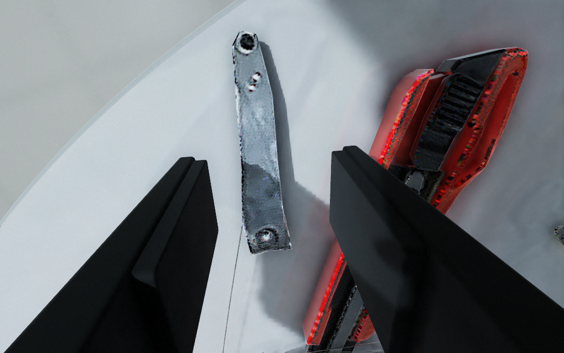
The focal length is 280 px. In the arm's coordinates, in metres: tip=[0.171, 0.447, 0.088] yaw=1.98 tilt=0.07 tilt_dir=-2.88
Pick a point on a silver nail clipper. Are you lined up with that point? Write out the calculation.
Silver nail clipper: pixel (264, 186)
Spot straight below the gripper: (269, 168)
Error right in the image ≈ -0.002 m
Error up in the image ≈ -0.007 m
Image right, in the arm's axes = (cos(yaw), sin(yaw)) = (cos(1.98), sin(1.98)) = (-0.398, 0.917)
Image up, in the arm's axes = (-sin(yaw), cos(yaw)) = (-0.917, -0.398)
Move = error right * image right + error up * image up = -0.002 * (-0.398, 0.917) + (-0.007) * (-0.917, -0.398) = (0.007, 0.001) m
New position = tip + move = (0.171, 0.447) + (0.007, 0.001) = (0.178, 0.448) m
Length of the move = sqrt(0.007^2 + 0.001^2) = 0.007 m
Lined up (within 0.02 m)? 0.007 < 0.02, so yes
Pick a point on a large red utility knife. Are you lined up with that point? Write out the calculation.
Large red utility knife: pixel (458, 131)
Spot straight below the gripper: (269, 168)
Error right in the image ≈ 0.064 m
Error up in the image ≈ 0.009 m
Image right, in the arm's axes = (cos(yaw), sin(yaw)) = (cos(1.98), sin(1.98)) = (-0.398, 0.917)
Image up, in the arm's axes = (-sin(yaw), cos(yaw)) = (-0.917, -0.398)
Move = error right * image right + error up * image up = 0.064 * (-0.398, 0.917) + 0.009 * (-0.917, -0.398) = (-0.034, 0.055) m
New position = tip + move = (0.171, 0.447) + (-0.034, 0.055) = (0.137, 0.502) m
Length of the move = sqrt((-0.034)^2 + 0.055^2) = 0.065 m
Lined up (within 0.02 m)? 0.065 >= 0.02, so no
